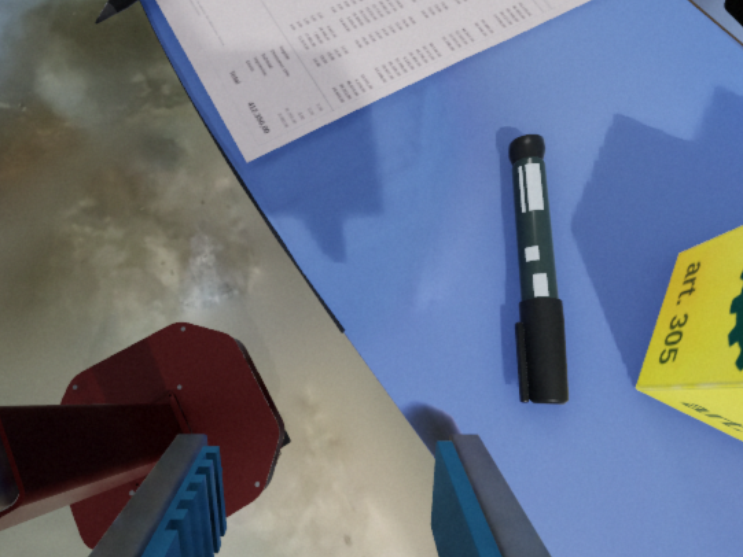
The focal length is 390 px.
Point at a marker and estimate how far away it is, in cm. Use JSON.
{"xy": [548, 327], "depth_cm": 17.0}
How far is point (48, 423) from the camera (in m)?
0.581
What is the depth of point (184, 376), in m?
1.044
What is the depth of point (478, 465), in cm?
7.0
